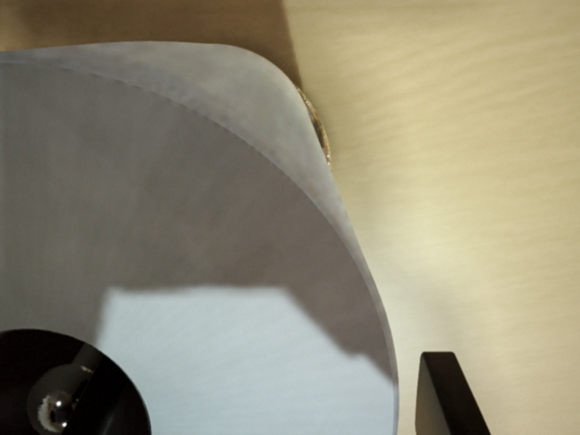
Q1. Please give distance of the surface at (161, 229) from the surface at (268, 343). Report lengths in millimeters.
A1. 29 mm

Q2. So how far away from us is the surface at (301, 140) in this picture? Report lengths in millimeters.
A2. 140 mm

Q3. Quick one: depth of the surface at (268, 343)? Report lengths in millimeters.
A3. 106 mm

